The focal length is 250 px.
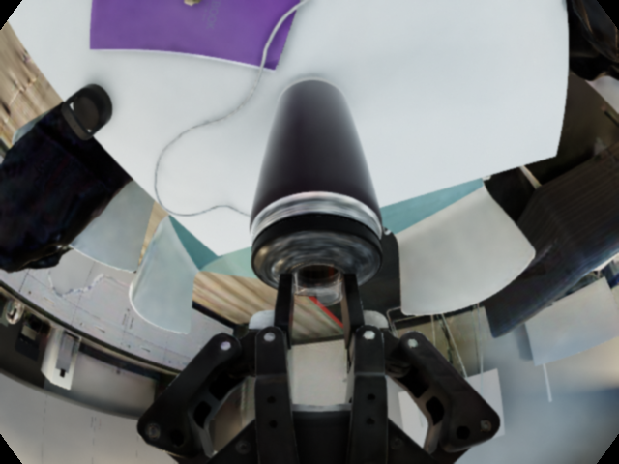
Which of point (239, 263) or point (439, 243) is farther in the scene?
point (239, 263)

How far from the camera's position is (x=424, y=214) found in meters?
0.848

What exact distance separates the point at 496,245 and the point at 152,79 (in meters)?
0.914

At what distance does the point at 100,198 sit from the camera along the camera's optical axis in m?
0.424

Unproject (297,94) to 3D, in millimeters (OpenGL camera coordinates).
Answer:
(-11, 130, -217)

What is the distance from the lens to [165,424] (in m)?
0.061

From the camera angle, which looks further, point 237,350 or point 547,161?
point 547,161

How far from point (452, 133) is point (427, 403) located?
355mm

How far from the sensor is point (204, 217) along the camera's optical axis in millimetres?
454

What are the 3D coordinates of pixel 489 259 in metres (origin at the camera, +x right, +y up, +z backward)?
(0.565, -0.086, -0.656)

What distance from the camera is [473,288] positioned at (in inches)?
26.80

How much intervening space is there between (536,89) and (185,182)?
58.7cm

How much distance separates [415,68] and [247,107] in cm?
21.9

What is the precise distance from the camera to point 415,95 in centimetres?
27.6

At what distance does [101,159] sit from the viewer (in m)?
0.431

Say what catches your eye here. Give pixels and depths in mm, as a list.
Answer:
- dark water bottle (321,148): 150 mm

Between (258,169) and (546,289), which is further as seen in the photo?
(546,289)

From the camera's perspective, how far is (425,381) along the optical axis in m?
0.094
